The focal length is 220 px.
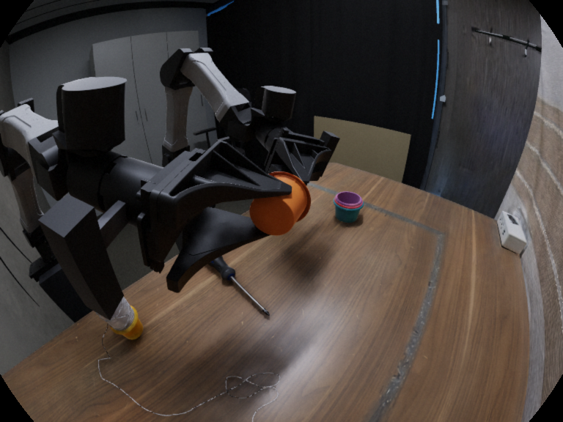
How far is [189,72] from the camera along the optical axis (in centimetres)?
41.0

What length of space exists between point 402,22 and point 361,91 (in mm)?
716

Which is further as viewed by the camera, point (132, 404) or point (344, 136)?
point (344, 136)

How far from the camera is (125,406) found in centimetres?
17.4

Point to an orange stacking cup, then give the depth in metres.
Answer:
[272, 211], 0.204 metres

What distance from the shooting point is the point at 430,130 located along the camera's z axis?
1396mm

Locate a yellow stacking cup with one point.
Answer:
(133, 333)

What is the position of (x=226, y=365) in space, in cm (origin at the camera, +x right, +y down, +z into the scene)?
(-7.6, 21.7, 25.6)

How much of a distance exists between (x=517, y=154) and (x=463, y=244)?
5.030 ft

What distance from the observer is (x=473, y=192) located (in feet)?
4.516

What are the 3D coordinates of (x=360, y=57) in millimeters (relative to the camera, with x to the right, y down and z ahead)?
(647, -1262, 1462)

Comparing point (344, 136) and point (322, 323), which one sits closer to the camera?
point (322, 323)

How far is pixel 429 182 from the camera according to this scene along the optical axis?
1634 millimetres

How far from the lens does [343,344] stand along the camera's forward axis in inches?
10.96

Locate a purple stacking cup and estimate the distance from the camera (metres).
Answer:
(340,197), 0.538 metres

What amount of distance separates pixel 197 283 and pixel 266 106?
344 mm

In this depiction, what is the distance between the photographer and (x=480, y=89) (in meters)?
0.998

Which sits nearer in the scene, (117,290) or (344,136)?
(117,290)

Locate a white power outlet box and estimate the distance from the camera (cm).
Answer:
[512, 228], 38.1 cm

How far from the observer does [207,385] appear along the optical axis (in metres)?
0.228

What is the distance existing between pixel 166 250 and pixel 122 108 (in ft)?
0.389
